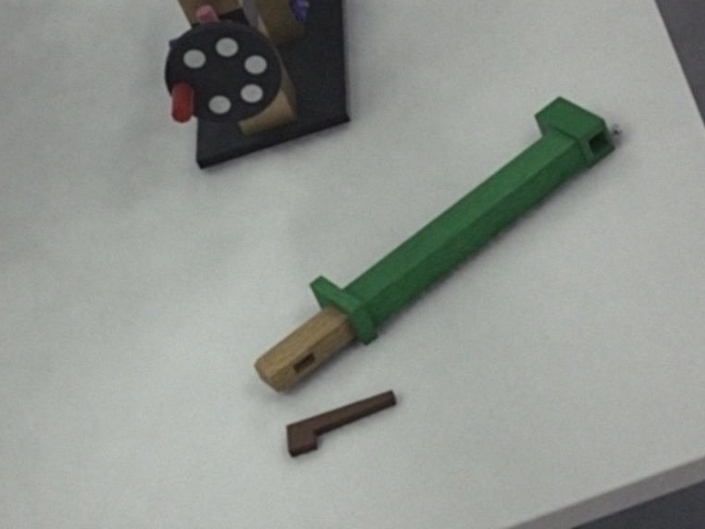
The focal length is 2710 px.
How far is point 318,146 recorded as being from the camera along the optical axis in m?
2.149

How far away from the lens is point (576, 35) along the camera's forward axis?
2135 millimetres

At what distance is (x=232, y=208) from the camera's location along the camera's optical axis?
6.983 feet

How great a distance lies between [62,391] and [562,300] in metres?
0.394

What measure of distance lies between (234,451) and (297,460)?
56mm

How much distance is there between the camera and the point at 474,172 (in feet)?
6.722

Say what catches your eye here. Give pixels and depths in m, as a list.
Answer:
- wedge (340, 418): 1.878 m
- handwheel (207, 57): 2.057 m
- long green beam (475, 217): 1.958 m

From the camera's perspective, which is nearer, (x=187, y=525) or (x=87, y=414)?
(x=187, y=525)

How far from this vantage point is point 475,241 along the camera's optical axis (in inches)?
77.36

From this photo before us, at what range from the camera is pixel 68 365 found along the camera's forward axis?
2053 millimetres

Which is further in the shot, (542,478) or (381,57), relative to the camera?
(381,57)

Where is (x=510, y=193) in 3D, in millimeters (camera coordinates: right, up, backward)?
(115, 52, -1967)

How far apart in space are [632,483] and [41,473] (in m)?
0.465

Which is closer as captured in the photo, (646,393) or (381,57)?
(646,393)

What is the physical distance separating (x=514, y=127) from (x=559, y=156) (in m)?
0.101

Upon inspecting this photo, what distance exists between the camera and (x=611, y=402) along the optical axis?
1802 mm

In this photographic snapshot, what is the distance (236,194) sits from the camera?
214.2 cm

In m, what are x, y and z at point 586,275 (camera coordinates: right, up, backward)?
(0.165, -0.008, -1.910)
